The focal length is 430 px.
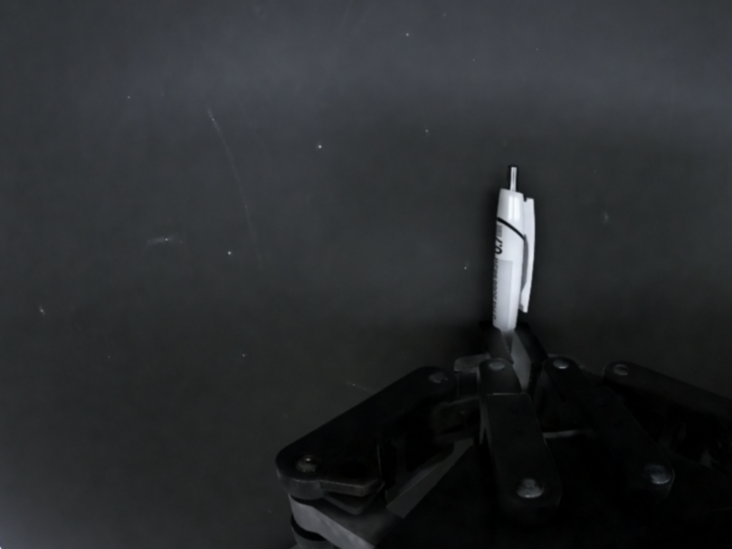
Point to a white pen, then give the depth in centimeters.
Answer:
(509, 222), 14.2 centimeters

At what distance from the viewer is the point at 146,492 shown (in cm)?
22.0

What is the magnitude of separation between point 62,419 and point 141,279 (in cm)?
12.8

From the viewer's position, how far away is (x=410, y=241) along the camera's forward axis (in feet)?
0.53

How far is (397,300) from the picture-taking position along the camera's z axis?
0.17 meters

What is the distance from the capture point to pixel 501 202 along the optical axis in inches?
5.64

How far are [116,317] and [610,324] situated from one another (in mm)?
228

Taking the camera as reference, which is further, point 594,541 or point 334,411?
point 334,411

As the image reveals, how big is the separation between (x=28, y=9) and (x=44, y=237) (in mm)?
121

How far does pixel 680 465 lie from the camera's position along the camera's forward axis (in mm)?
69

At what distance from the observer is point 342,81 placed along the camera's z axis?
5.77 inches

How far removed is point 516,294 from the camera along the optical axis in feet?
0.49

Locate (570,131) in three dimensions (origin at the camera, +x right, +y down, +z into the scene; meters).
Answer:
(0.076, -0.055, 0.142)

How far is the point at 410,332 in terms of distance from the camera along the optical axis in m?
0.17

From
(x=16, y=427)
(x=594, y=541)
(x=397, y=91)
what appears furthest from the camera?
(x=16, y=427)

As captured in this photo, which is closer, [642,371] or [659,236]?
[642,371]

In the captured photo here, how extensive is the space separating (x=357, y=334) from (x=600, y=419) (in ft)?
0.35

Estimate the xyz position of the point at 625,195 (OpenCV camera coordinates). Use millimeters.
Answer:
(103, -32, 146)
